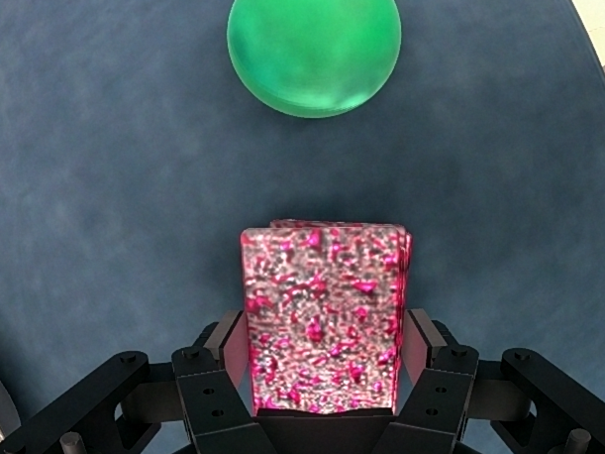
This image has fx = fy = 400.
nearer of the green ball seen at (293,48) and the surface at (265,368) ... the green ball seen at (293,48)
the surface at (245,397) observed depth ... 19.1 centimetres
the surface at (568,425) observed depth ... 6.5 centimetres
distance camera to the surface at (382,279) ... 14.5 centimetres
